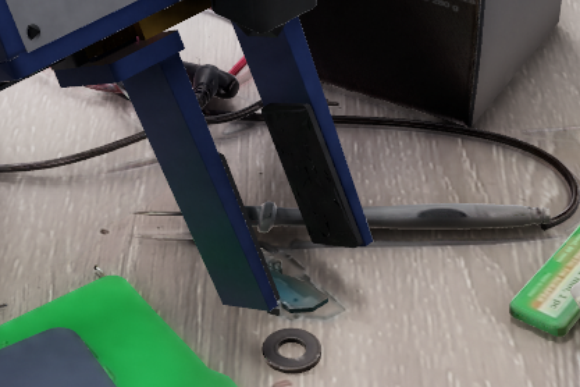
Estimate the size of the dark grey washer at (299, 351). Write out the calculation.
Actual size ≈ 1.9 cm
Opposite edges: (261, 351), (321, 351)
Apparent size = 321 − 261 = 60 px
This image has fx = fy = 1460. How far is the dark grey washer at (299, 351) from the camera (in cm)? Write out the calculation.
Depth = focal length × actual size / apparent size = 1460 × 1.9 / 60 = 46.2 cm
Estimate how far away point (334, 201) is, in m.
0.478
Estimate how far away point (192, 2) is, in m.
0.444
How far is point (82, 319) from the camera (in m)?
0.483
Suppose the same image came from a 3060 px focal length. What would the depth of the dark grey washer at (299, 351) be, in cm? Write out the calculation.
Depth = focal length × actual size / apparent size = 3060 × 1.9 / 60 = 96.9 cm
